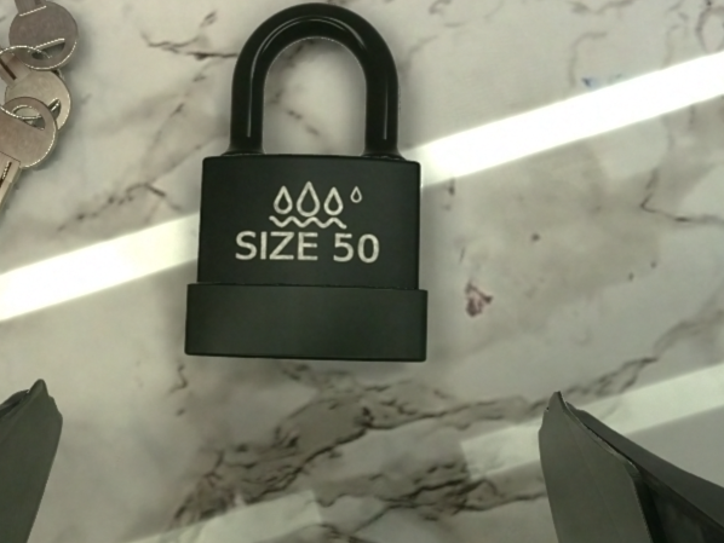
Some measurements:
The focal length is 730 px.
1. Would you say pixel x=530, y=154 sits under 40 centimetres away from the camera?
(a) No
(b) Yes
b
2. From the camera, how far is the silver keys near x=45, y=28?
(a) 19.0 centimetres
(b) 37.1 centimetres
a
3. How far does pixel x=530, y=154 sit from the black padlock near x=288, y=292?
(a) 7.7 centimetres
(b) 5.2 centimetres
a
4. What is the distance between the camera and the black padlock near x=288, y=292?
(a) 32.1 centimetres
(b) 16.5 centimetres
b
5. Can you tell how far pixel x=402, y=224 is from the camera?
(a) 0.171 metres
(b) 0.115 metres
a
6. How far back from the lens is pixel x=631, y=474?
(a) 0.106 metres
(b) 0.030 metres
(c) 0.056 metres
a
